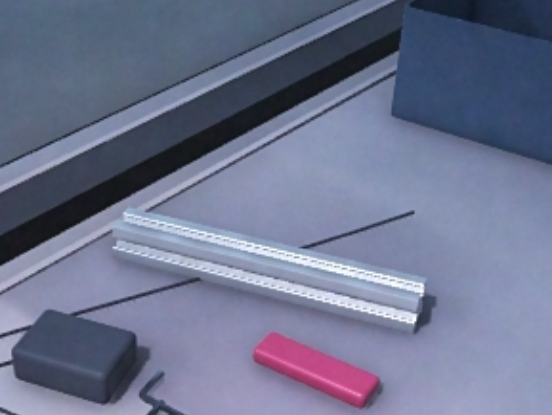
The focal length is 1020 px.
[request] Depth estimate for the lighter located at (285, 350), please.
[reply] About 68.1 cm
[request] Which is more close to camera, the profile located at (214, 262) or the charger located at (71, 352)?
[reply] The charger
[request] Distance from camera to the surface at (417, 23): does it exceed 200 cm? Reply YES or NO.
[reply] NO
[request] Length of the straight line joining the lighter located at (285, 350) and the profile located at (214, 262)?
[reply] About 10.9 cm
[request] Could you check which is nearer to the camera, the surface at (23, 220) or the surface at (266, 21)?
[reply] The surface at (23, 220)
